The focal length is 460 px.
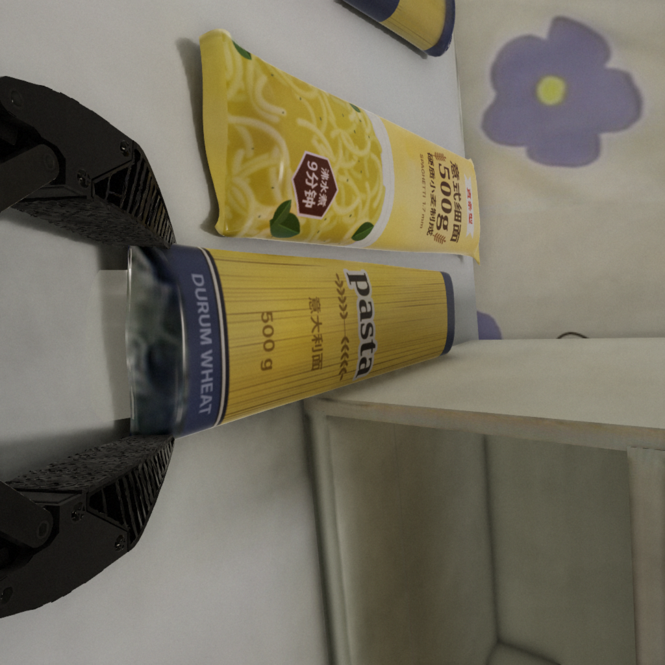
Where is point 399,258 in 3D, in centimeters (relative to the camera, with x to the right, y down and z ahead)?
(5.3, -5.9, 36.3)

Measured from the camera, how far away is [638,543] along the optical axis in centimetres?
17.6

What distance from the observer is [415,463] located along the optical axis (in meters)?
0.35

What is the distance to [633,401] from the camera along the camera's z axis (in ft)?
0.67

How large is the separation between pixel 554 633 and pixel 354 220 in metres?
0.45

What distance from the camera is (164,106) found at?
0.679ft

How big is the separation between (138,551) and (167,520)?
0.054 ft

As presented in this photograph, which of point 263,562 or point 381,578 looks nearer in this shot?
point 263,562

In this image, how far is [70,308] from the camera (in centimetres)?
17.5

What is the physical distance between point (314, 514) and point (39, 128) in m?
0.24

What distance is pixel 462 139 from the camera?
18.17 inches

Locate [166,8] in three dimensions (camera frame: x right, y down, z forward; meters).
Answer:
(-0.075, -0.147, 0.209)

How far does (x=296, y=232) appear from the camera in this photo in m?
0.25

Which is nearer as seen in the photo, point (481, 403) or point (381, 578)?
point (481, 403)

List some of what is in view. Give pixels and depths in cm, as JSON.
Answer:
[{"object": "yellow pasta bag", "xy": [270, 184], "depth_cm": 22.2}]

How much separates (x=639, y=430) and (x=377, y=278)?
0.16 meters

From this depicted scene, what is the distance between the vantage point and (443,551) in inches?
15.08

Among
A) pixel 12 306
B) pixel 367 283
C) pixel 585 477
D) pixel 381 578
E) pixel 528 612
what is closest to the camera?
pixel 12 306
